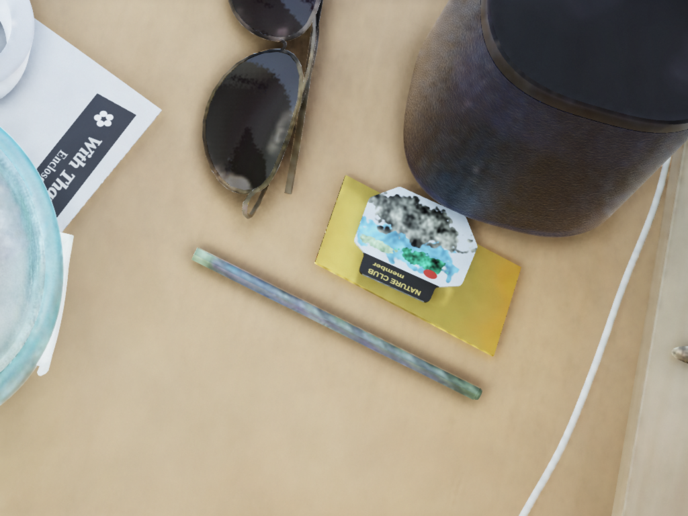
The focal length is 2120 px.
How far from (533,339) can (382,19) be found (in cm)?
18.2

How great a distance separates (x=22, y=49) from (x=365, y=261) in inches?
7.65

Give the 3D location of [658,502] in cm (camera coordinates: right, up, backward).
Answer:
(15.1, -11.7, -101.6)

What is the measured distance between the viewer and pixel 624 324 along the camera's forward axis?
41.78 inches

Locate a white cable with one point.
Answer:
(621, 295)

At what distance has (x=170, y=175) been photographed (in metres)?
1.035

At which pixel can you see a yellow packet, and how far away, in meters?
(476, 311), 1.043 meters

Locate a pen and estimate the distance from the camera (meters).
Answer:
[418, 367], 1.025 meters

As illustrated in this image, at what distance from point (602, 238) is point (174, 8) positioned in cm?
24.5

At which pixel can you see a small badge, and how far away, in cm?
(422, 256), 104.4 cm

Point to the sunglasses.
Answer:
(242, 142)

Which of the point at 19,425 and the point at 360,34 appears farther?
the point at 360,34

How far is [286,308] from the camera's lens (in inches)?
40.40

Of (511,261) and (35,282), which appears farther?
(511,261)

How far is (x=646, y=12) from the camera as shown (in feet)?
3.063

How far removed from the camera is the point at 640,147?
0.944 m

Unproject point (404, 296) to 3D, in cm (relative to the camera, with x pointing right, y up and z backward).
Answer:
(3.0, -1.9, -103.8)

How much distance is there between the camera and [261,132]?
1.029 metres

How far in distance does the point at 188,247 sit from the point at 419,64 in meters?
0.149

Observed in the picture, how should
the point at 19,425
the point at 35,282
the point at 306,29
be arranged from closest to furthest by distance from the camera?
the point at 35,282 → the point at 19,425 → the point at 306,29

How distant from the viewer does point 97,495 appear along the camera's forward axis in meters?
0.978

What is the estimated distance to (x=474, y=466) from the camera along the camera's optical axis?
3.351 ft
